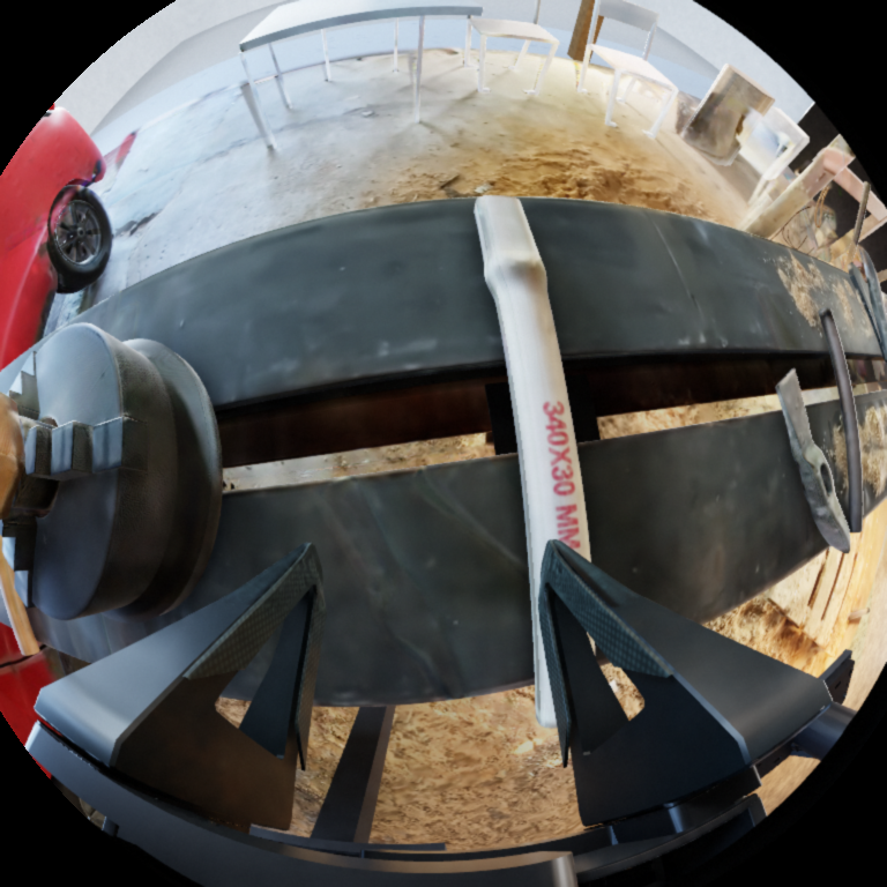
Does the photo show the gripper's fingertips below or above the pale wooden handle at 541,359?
Below
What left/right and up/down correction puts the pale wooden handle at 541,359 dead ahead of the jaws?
Right 0.060 m, up 0.032 m
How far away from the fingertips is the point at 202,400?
0.180 m
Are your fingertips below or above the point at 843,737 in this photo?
Above
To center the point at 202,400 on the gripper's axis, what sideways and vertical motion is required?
Left 0.141 m, up 0.014 m
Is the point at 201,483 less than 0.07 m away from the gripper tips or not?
No
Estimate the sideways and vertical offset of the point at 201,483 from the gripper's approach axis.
Left 0.131 m, down 0.024 m
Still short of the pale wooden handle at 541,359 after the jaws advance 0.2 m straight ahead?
No
